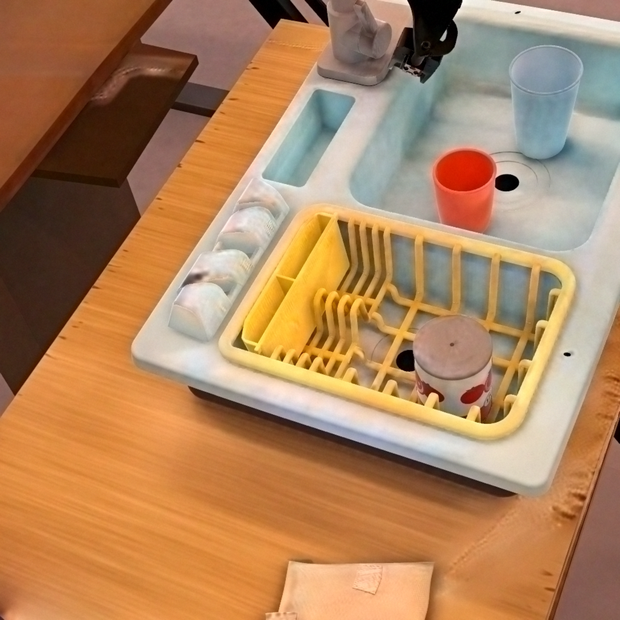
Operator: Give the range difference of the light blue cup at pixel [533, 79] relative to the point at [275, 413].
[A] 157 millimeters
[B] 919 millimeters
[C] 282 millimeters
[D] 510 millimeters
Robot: A
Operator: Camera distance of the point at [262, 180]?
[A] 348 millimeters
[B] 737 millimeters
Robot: B
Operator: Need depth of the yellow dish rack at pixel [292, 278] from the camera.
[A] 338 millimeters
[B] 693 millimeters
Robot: B
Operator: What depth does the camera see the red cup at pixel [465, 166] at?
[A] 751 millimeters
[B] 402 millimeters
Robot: A
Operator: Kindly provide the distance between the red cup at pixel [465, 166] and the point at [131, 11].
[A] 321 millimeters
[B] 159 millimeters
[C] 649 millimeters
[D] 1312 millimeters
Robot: A
